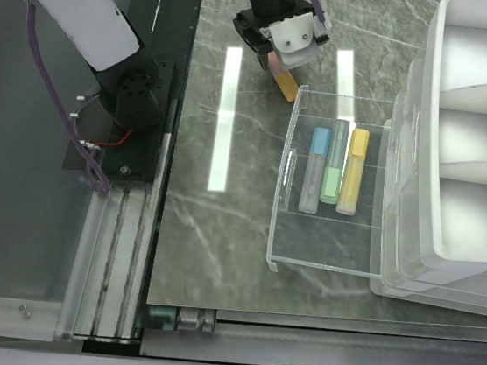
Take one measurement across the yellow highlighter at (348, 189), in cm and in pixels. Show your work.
Actual span ≈ 7.4 cm
Opposite edges: (344, 214), (355, 158)
Apparent span = √((355 − 344)² + (214 − 158)²) = 57 px
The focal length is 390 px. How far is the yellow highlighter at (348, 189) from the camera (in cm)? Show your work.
Distance = focal length × actual span / apparent span = 390 × 7.4 / 57 = 50.6 cm
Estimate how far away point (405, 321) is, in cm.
44.4
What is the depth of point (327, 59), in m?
0.598
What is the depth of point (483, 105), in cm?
31.0
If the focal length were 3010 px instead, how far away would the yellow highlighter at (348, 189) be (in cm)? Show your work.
Distance = focal length × actual span / apparent span = 3010 × 7.4 / 57 = 390.8 cm
